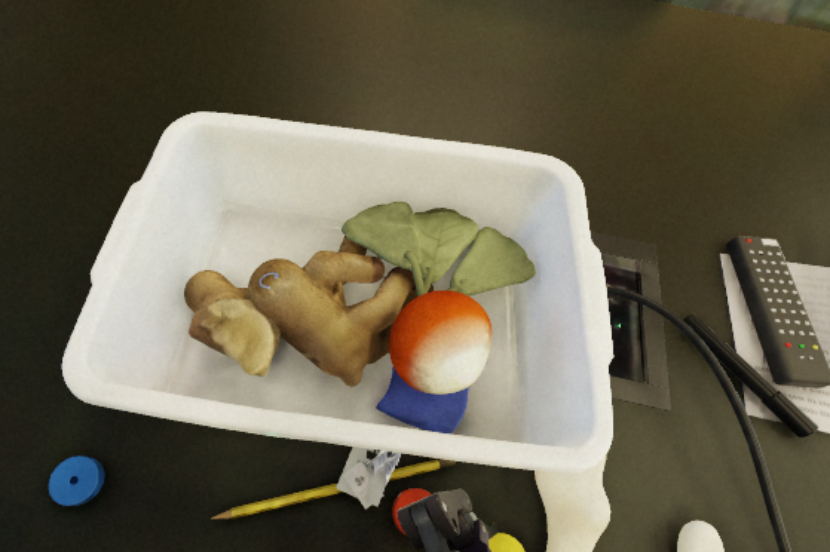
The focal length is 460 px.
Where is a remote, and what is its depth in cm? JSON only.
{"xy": [793, 328], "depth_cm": 43.6}
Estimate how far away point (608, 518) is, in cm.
31.8
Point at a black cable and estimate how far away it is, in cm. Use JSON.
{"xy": [741, 413], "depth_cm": 36.2}
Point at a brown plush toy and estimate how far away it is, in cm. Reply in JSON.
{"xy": [339, 349], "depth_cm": 35.7}
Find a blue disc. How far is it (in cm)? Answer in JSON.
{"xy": [58, 490], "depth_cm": 34.6}
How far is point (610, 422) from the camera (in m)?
0.295
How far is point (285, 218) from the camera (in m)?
0.478
